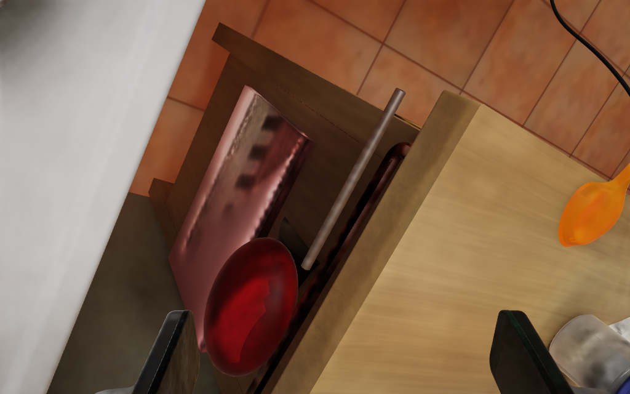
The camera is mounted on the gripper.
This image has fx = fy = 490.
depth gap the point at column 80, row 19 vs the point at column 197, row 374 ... 0.092m.
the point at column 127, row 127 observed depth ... 0.263m.
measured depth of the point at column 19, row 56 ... 0.231m.
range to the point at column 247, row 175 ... 0.777m.
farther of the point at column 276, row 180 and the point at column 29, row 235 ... The point at column 276, row 180.
